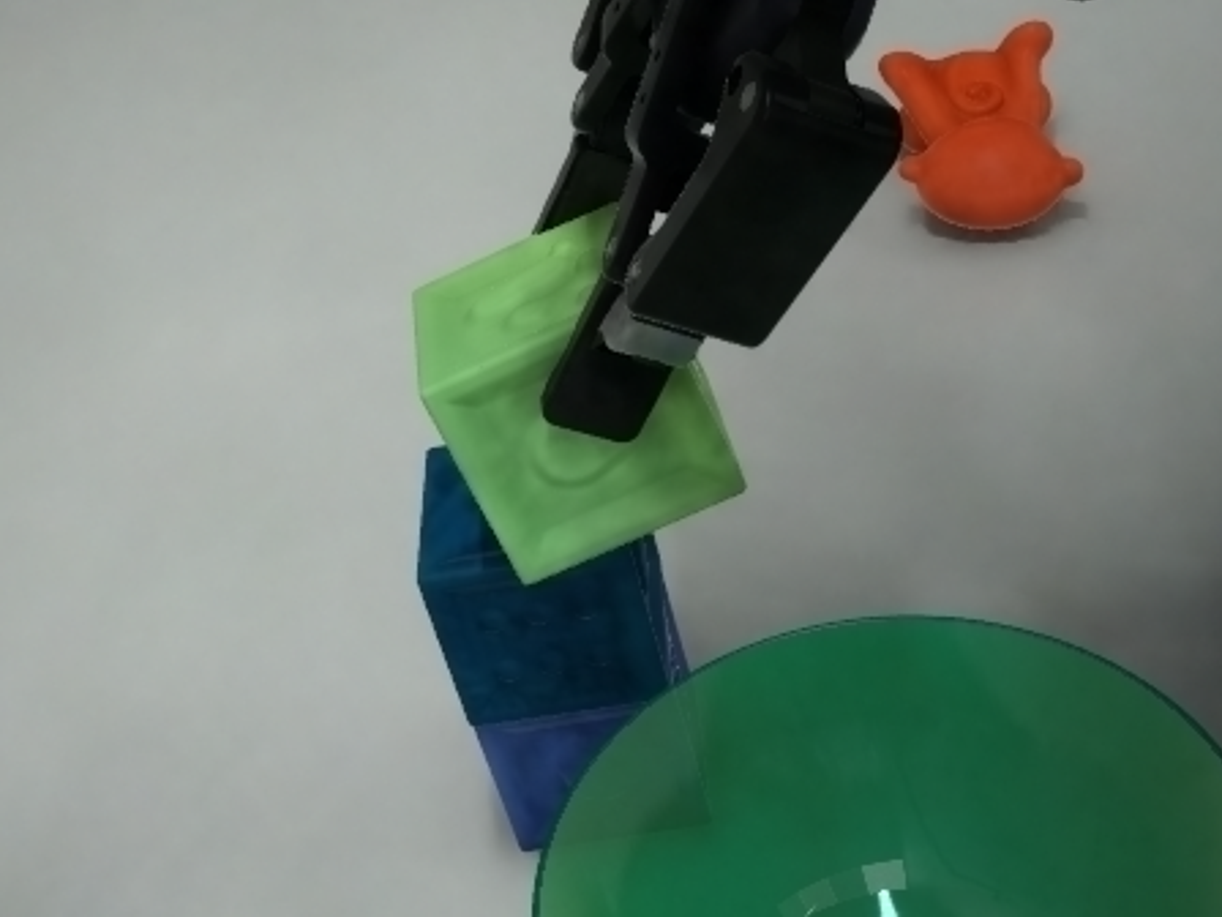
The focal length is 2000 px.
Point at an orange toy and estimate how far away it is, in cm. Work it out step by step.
Location: (972, 154)
Edge pixels: (908, 149), (1049, 117)
Size in the image = sqrt((1049 - 908)**2 + (149 - 117)**2) = 145 px
Actual size ~ 5.3 cm
Depth = focal length * actual size / size in the image = 2000 * 5.3 / 145 = 73.1 cm
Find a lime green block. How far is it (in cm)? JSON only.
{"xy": [675, 473], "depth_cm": 43.0}
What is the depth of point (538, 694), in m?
0.518
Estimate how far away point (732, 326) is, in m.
0.374
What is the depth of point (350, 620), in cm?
65.6
